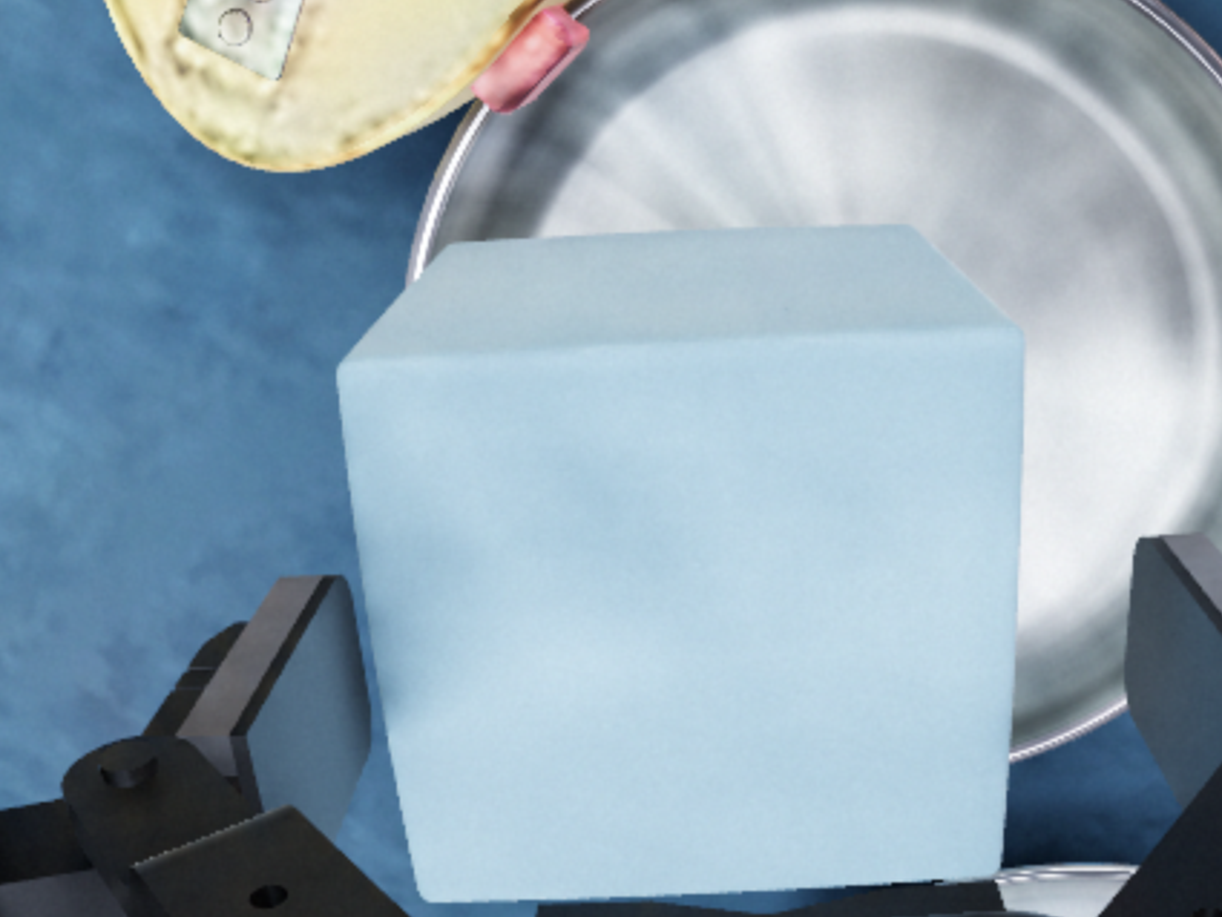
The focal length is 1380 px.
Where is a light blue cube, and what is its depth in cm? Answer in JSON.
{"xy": [723, 651], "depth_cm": 14.5}
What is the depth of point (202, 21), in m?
0.16
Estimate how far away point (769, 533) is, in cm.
14.1
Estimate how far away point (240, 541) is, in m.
0.23
